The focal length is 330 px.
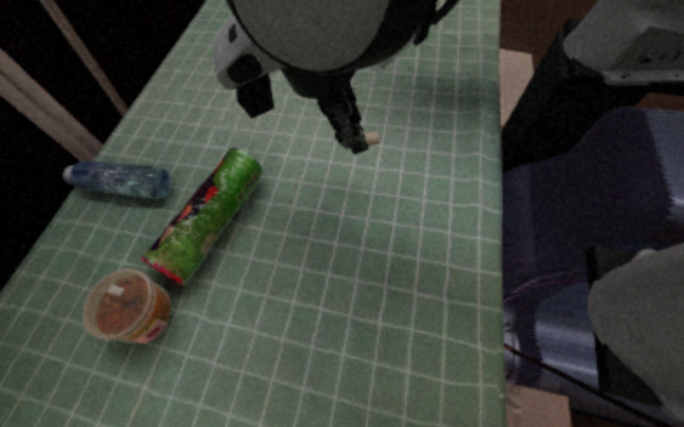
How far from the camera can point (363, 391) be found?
0.39 meters

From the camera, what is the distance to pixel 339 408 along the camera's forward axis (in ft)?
1.26

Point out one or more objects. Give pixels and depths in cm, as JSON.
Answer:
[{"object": "green chips can", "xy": [229, 180], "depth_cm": 46.6}, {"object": "clear plastic jar", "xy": [159, 323], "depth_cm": 40.4}, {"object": "clear blue plastic bottle", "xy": [140, 178], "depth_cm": 48.3}]

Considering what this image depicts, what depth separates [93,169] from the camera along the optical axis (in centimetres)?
49.2

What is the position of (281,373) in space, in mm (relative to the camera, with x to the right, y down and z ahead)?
(-75, 195, 399)

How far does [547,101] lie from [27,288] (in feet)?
3.15

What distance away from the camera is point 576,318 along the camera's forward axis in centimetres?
76.6

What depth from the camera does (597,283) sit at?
1.421ft

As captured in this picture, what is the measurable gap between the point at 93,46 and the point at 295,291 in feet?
3.67

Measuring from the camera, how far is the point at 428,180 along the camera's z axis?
1.739ft

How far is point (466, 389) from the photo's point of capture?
1.291 ft

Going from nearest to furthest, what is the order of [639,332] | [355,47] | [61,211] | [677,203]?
[355,47] → [639,332] → [677,203] → [61,211]

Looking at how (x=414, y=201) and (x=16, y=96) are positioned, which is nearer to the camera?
(x=414, y=201)

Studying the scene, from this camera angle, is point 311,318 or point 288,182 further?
point 288,182

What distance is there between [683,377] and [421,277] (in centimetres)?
24.9

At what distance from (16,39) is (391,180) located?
811mm

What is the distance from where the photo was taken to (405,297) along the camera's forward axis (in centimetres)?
44.3

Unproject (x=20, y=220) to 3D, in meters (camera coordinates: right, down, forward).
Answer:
(-0.717, 0.016, 0.667)
